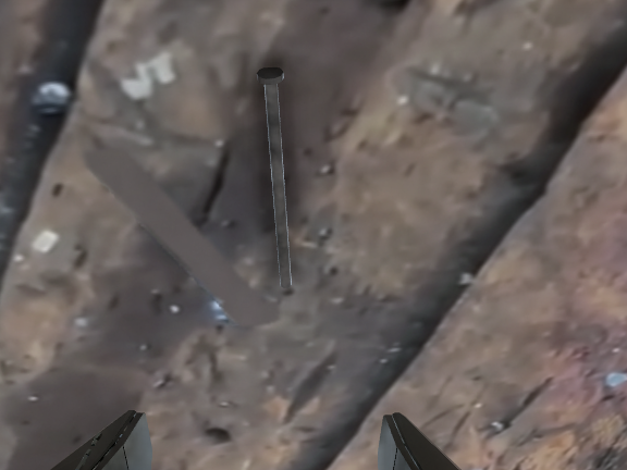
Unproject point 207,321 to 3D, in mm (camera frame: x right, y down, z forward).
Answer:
(-20, 16, 173)

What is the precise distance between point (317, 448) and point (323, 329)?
0.112ft

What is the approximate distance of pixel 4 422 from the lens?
0.613 ft

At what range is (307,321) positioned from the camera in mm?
174

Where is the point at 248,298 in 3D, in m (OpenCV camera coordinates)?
(-0.012, 0.012, 0.170)

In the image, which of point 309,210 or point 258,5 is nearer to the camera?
point 258,5

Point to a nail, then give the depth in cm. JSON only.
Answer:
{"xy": [270, 79], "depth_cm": 13.8}

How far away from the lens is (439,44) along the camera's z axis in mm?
140

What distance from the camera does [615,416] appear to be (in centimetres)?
19.2

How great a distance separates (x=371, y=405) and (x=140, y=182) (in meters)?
0.068

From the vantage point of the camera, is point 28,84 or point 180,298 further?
point 180,298

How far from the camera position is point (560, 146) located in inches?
5.96

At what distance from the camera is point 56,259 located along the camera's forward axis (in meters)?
0.162

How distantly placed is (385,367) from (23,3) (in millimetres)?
94

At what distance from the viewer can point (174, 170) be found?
15.2 cm

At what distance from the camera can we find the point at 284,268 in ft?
0.531

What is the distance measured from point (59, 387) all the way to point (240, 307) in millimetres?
41
